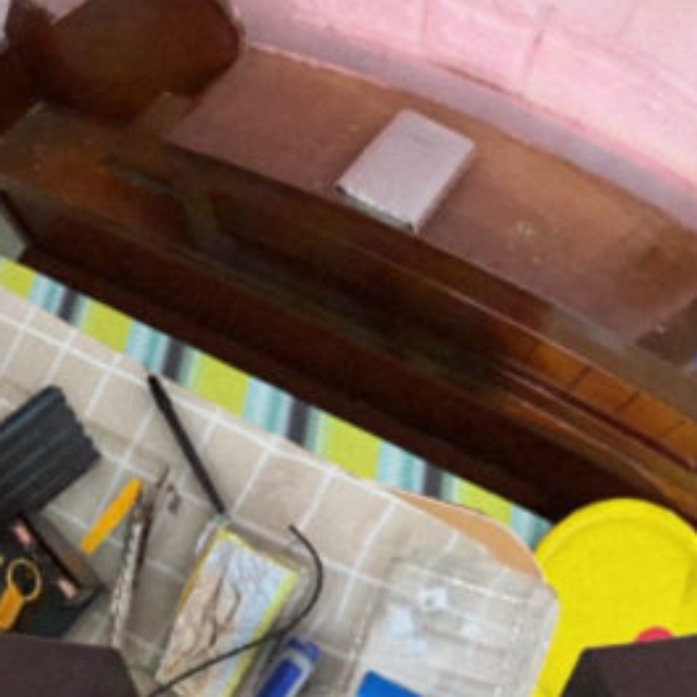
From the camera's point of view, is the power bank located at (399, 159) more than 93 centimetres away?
no
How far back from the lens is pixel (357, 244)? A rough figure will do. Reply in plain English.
45 centimetres or so.
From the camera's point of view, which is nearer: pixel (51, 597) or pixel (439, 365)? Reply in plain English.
Pixel (51, 597) is nearer the lens.
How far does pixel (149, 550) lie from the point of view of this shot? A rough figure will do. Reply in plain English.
I'd say 32 centimetres.
